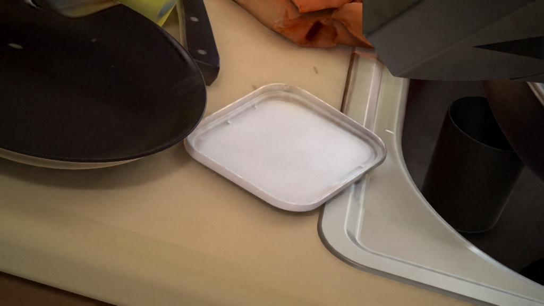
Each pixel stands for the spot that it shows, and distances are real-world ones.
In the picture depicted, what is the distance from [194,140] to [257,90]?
7.4 centimetres

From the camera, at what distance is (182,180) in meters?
1.119

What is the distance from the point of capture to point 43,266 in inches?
41.49

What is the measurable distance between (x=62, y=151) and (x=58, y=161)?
0.165 feet

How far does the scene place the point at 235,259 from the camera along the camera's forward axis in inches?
42.06

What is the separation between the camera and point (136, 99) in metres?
1.174

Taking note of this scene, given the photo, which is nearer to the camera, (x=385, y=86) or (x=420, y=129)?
(x=385, y=86)

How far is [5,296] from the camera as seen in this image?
1099 mm

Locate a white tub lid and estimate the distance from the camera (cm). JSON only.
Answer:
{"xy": [333, 150], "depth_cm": 118.2}

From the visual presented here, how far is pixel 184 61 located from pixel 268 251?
15.9cm

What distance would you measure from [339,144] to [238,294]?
6.86 inches

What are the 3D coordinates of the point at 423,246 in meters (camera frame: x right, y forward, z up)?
(0.092, 1.133, -0.056)

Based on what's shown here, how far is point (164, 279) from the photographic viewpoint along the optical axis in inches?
41.31

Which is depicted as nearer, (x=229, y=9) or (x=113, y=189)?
(x=113, y=189)

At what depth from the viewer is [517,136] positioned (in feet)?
4.279

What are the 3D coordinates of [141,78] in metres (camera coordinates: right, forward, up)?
(-0.083, 1.187, 0.047)

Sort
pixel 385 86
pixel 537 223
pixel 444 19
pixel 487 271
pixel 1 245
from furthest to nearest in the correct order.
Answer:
pixel 537 223 > pixel 385 86 > pixel 487 271 > pixel 1 245 > pixel 444 19

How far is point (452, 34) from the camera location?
3.061 ft
